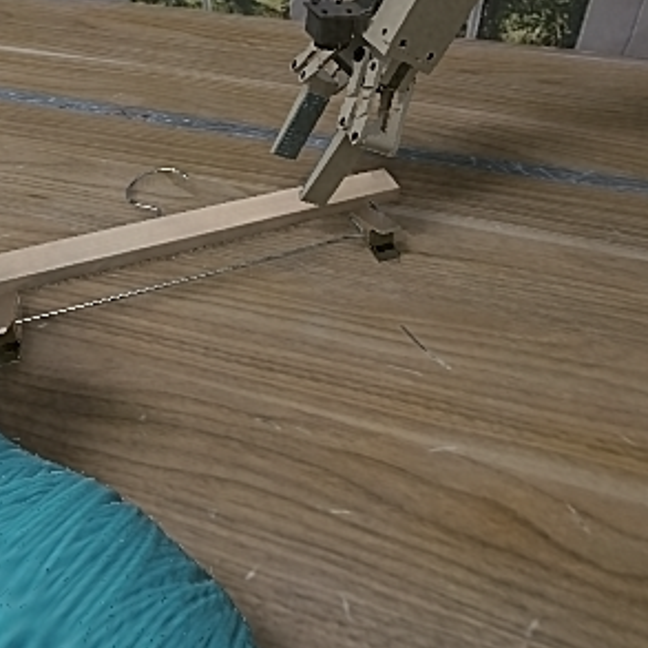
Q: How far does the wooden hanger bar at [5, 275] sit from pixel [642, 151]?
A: Estimated: 50.4 centimetres.
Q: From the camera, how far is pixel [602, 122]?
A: Roughly 53.3 centimetres from the viewpoint.
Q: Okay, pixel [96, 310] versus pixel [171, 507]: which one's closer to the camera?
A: Pretty sure it's pixel [171, 507].
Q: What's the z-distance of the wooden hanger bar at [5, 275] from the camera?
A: The wooden hanger bar at [5, 275] sits about 36.5 centimetres away.
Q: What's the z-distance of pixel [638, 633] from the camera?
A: The camera is 27.8 centimetres from pixel [638, 633].
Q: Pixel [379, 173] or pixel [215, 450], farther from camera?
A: The more distant is pixel [379, 173].
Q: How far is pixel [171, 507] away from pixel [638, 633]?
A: My estimate is 19.5 centimetres.
